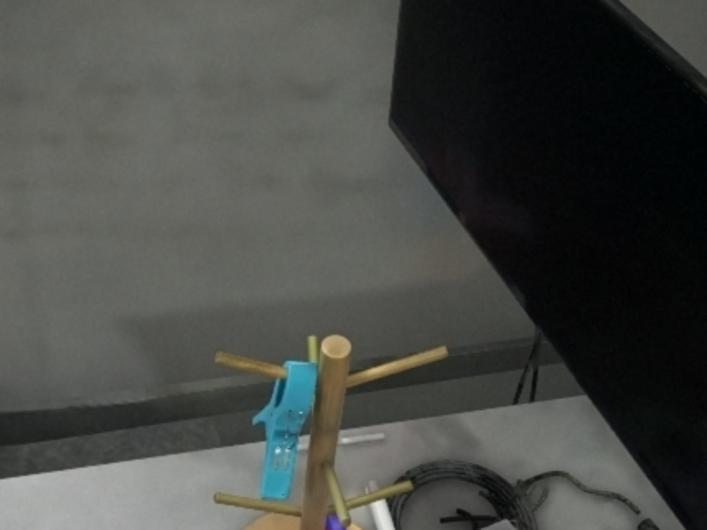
Can you measure the spot at [551, 294] to the blue clothes peg near [281, 406]? Answer in a sentence.
=> Between the spot at [551, 294] and the blue clothes peg near [281, 406], the distance is 0.35 metres.
I want to know how far the spot at [31, 296] is from the camera. Answer in a sentence.
=> The spot at [31, 296] is at a depth of 1.63 metres.
Please tell me the depth of the blue clothes peg near [281, 406] as seen from the camera. Answer in a sentence.
=> Along the camera's viewing axis, the blue clothes peg near [281, 406] is 0.78 metres out.
I'd like the distance from the camera to the spot at [294, 43]. Answer in a sentence.
=> By my estimate, the spot at [294, 43] is 1.43 metres from the camera.
